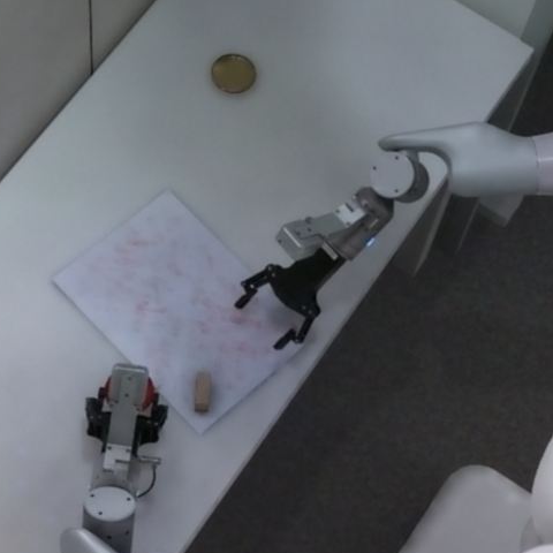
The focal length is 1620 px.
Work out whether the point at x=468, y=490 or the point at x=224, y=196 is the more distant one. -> The point at x=468, y=490.
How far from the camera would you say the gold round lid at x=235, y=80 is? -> ~2.36 m.
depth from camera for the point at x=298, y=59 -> ~2.38 m.
